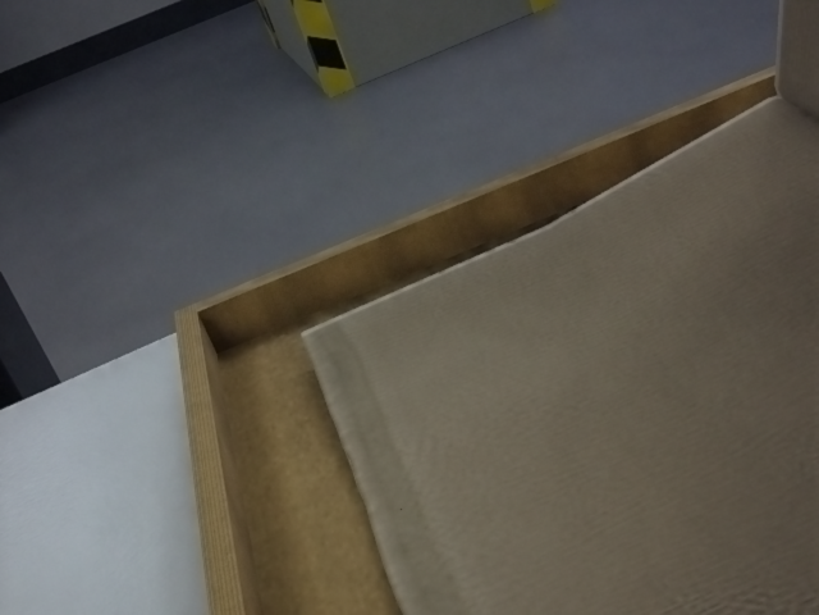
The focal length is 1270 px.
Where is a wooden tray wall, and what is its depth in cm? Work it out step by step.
Location: (673, 127)
Opposite edges: (484, 184), (504, 234)
Span in the image = √((504 - 484)² + (234 - 184)²) = 54 px
Real span ≈ 1.9 cm
Depth = focal length × real span / span in the image = 1270 × 1.9 / 54 = 44.7 cm
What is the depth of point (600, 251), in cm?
37.8
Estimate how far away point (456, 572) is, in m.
0.283
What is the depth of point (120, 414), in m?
0.438
